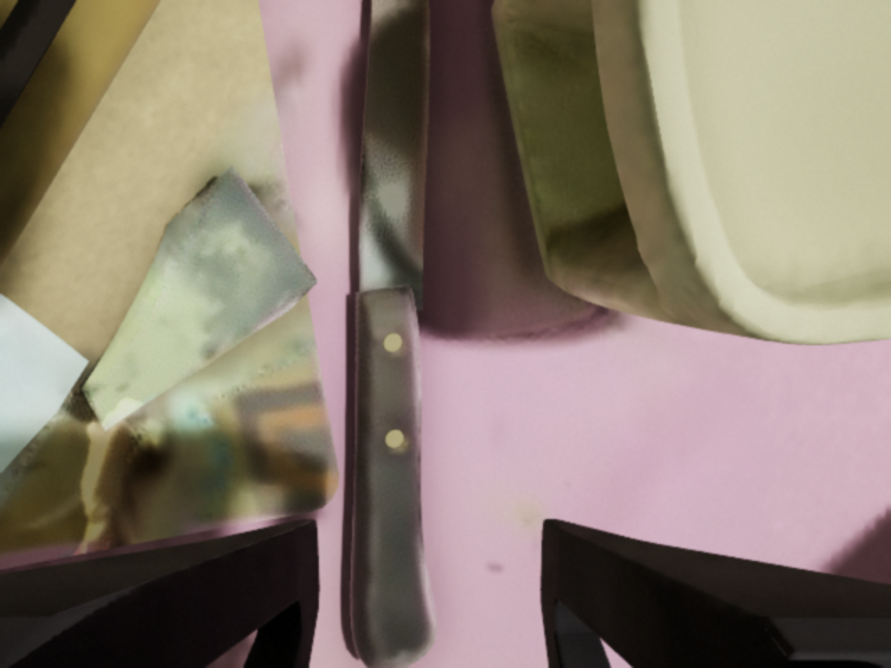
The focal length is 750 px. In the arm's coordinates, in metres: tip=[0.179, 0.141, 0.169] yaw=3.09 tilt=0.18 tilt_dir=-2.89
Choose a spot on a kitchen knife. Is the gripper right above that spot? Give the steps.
Kitchen knife: pixel (376, 576)
Where the gripper would land: (386, 428)
Gap right in the picture ~ -0.003 m
Gap up in the picture ~ -0.040 m
Picture right, in the arm's axes = (cos(yaw), sin(yaw)) = (cos(3.09), sin(3.09)) = (-0.999, 0.052)
Picture up, in the arm's axes = (-sin(yaw), cos(yaw)) = (-0.052, -0.999)
Move = gap right * picture right + gap up * picture up = -0.003 * (-0.999, 0.052) + (-0.040) * (-0.052, -0.999) = (0.005, 0.040) m
Target = tip + move = (0.179, 0.141) + (0.005, 0.040) = (0.184, 0.181) m
Length of the move = sqrt(0.005**2 + 0.040**2) = 0.040 m
Lined up (within 0.02 m)? 0.040 >= 0.02, so no
